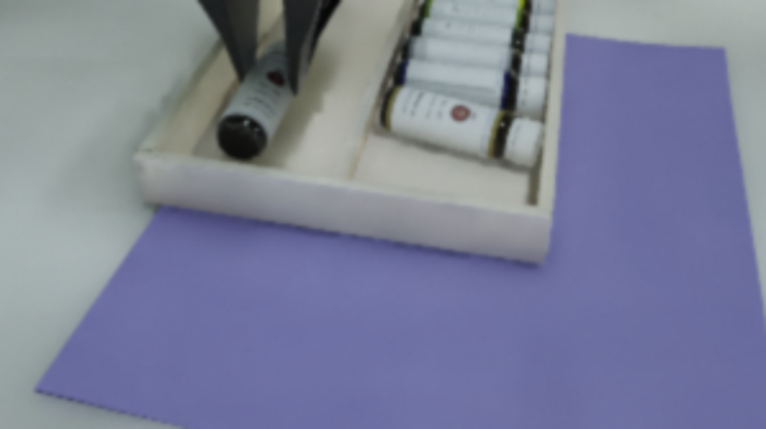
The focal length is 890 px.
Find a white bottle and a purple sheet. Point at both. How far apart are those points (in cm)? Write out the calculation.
White bottle: at (240, 124), depth ~ 38.6 cm
Purple sheet: at (589, 353), depth ~ 33.8 cm
Gap in the image plane ~ 16.5 cm
Depth gap = 38.6 - 33.8 = 4.8 cm
Straight-line distance = sqrt(gap in the image plane**2 + depth gap**2) = sqrt(16.5**2 + 4.8**2) = 17.2 cm
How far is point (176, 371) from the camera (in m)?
0.325
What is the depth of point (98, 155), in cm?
43.7
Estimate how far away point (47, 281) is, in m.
0.365
